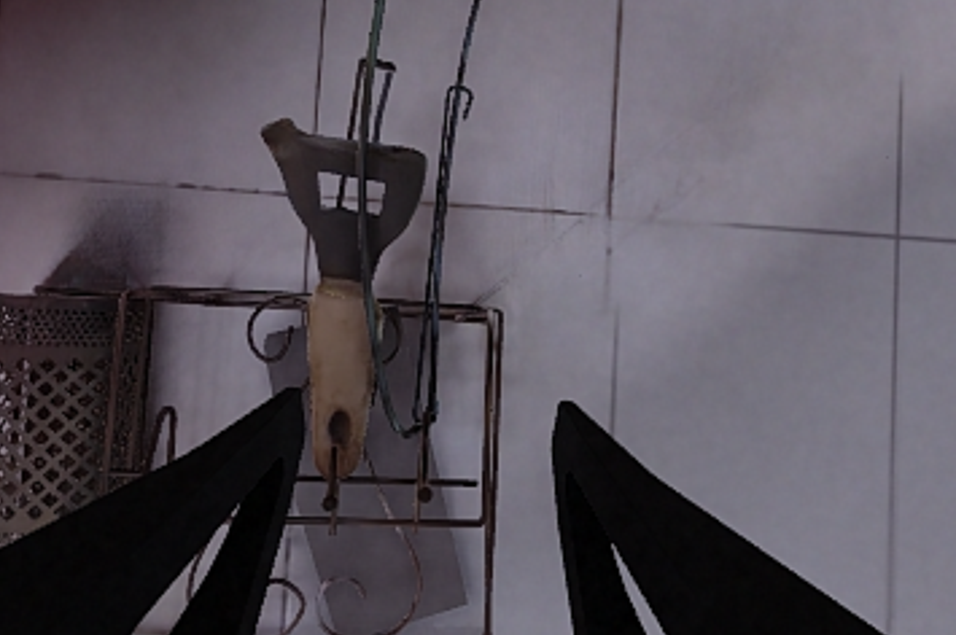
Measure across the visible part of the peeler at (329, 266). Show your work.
Physical span ~ 13.2 cm
Edges: (309, 135), (360, 462)
Span in pixels = sqrt((360 - 309)**2 + (462 - 135)**2) = 331 px
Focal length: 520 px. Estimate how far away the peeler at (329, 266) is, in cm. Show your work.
Distance = focal length * physical span / span in pixels = 520 * 13.2 / 331 = 20.7 cm
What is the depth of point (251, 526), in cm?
9.7
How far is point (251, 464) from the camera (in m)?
0.09
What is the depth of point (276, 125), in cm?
19.3
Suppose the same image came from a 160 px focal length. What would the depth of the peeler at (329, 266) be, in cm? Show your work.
Distance = focal length * physical span / span in pixels = 160 * 13.2 / 331 = 6.4 cm
